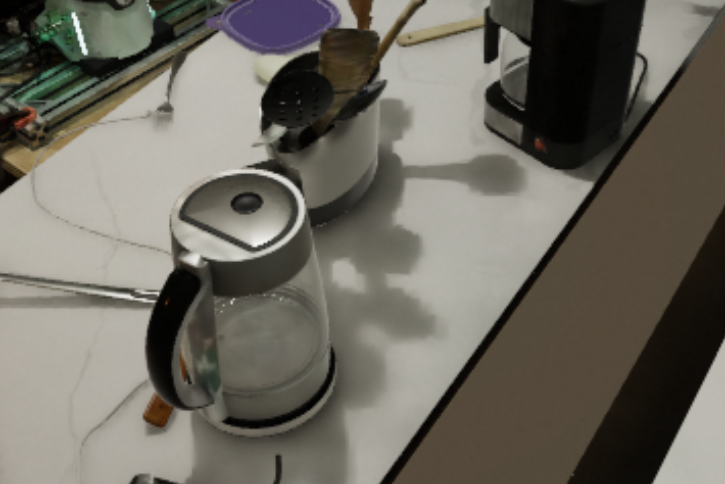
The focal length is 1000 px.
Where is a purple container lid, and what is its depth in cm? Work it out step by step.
Pixel: (288, 9)
Endpoints: (228, 36), (332, 2)
Size in the image = √((332 − 228)² + (36 − 2)²) = 109 px
Real size ≈ 17.7 cm
Distance = focal length × real size / size in the image = 1000 × 17.7 / 109 = 162.4 cm
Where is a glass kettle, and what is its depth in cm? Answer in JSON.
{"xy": [262, 268], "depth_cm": 87.3}
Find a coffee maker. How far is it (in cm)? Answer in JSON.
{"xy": [556, 25], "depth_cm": 116.6}
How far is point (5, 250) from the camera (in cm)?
120.4
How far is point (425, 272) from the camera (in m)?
1.174
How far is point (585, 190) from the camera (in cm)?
127.5
